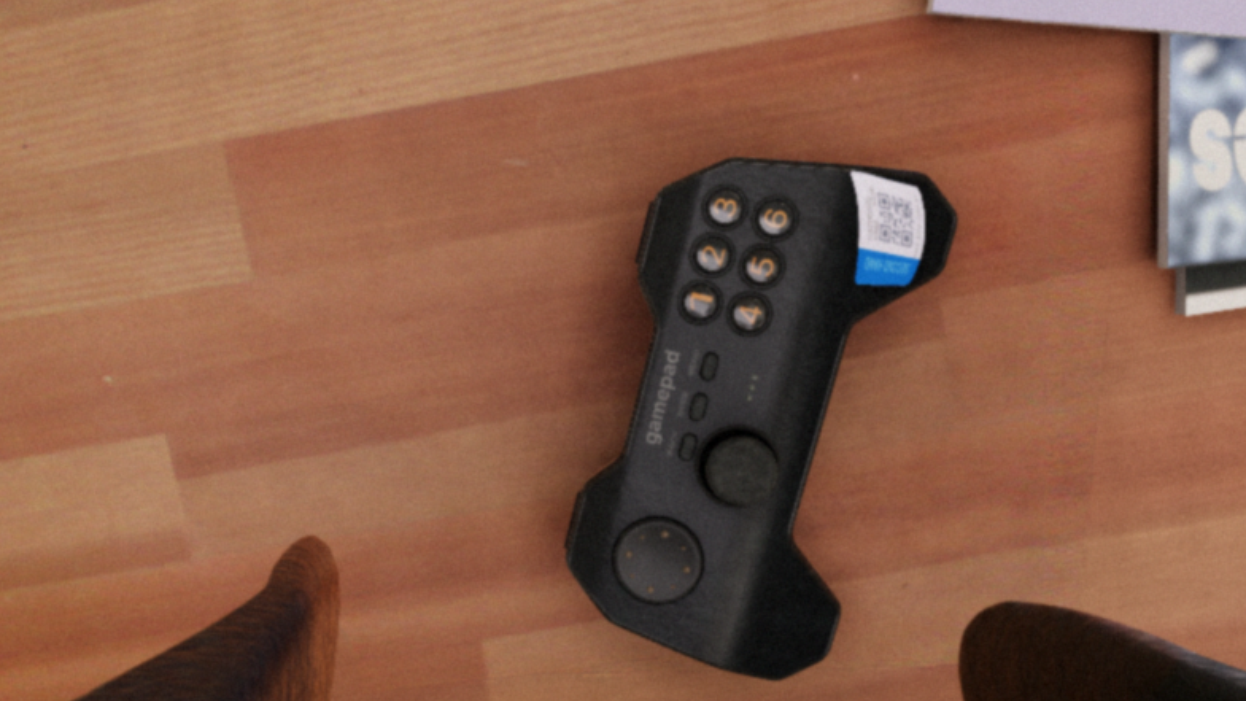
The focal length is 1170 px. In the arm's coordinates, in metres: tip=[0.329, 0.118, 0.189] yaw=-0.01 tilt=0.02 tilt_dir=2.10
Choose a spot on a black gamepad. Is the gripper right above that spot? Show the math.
Black gamepad: at (774, 326)
Going straight down, the gripper lands at: (551, 376)
Error right in the image ~ 0.059 m
Error up in the image ~ 0.024 m
Image right, in the arm's axes = (cos(yaw), sin(yaw)) = (cos(-0.01), sin(-0.01)) = (1.000, -0.010)
Image up, in the arm's axes = (-sin(yaw), cos(yaw)) = (0.010, 1.000)
Move = error right * image right + error up * image up = 0.059 * (1.000, -0.010) + 0.024 * (0.010, 1.000) = (0.059, 0.023) m
Target = tip + move = (0.329, 0.118) + (0.059, 0.023) = (0.388, 0.141) m
Distance to move = sqrt(0.059**2 + 0.023**2) = 0.063 m
Lined up (within 0.02 m)? 0.063 >= 0.02, so no
